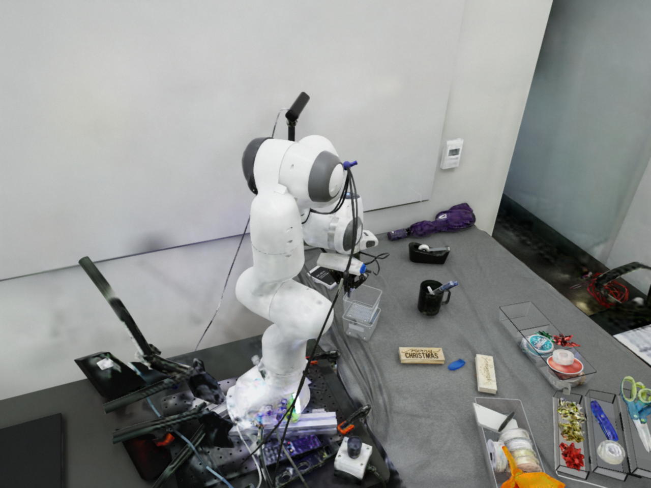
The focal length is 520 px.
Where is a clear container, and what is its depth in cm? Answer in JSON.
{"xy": [358, 301], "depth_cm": 171.6}
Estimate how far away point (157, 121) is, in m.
1.602
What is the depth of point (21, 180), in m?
1.537
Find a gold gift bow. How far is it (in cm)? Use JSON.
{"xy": [569, 434], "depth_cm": 138.1}
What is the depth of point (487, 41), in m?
1.925
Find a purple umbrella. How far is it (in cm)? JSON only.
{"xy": [424, 227], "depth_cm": 219.2}
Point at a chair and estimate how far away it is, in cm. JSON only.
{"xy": [637, 315], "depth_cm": 226.0}
